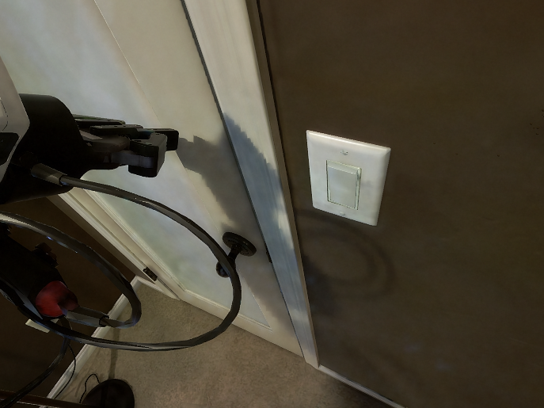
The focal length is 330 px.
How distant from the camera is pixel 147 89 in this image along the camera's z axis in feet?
1.192

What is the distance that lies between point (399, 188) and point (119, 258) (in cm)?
134.6

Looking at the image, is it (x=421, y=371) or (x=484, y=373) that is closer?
(x=484, y=373)

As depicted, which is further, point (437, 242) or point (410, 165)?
point (437, 242)

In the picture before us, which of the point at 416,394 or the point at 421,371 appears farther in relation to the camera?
the point at 416,394

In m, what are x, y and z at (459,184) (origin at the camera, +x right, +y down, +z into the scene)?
(0.152, -0.016, 0.269)

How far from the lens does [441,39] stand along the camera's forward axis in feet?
0.623

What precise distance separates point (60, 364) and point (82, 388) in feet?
0.467

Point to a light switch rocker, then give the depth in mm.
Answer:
(338, 188), 334 mm

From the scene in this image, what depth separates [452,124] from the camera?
0.230 m

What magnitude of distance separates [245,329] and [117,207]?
0.789 m

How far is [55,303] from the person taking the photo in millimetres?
213

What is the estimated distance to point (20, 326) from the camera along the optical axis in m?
1.131

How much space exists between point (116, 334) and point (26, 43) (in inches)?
53.64

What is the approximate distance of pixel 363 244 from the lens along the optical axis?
1.351ft

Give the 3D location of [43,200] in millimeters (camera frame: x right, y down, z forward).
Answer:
(-730, -13, 1070)

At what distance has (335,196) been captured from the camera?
34.8 centimetres

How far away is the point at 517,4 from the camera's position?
0.162 meters
